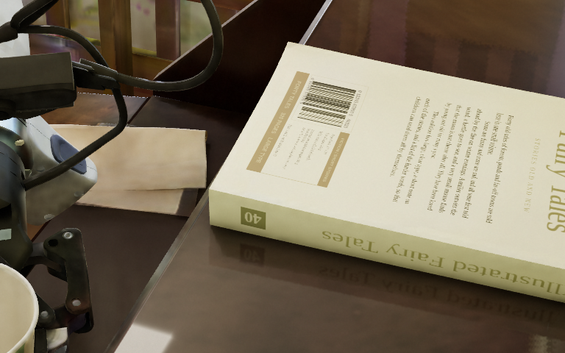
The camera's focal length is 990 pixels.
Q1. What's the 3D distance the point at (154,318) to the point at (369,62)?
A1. 19.6 centimeters.

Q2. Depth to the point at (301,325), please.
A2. 41.3 centimeters.

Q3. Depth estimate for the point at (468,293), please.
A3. 43.3 centimeters.

